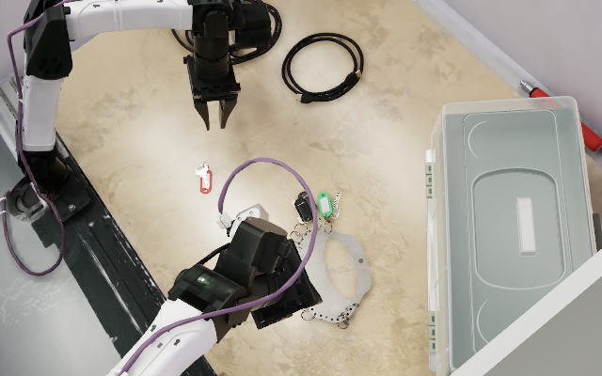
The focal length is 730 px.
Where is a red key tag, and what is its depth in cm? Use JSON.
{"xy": [202, 172], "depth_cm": 134.1}
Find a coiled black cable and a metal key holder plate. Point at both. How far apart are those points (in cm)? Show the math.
Coiled black cable: pixel (309, 97), depth ≈ 135.3 cm
Metal key holder plate: pixel (327, 294), depth ≈ 118.8 cm
Difference across the image ≈ 34.2 cm
Depth difference = 135.3 - 118.8 = 16.5 cm
Total distance = sqrt(difference across the image^2 + depth difference^2) = sqrt(34.2^2 + 16.5^2) = 38.0 cm
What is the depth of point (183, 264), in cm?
127.2
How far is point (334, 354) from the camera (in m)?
1.148
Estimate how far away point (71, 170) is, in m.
1.407
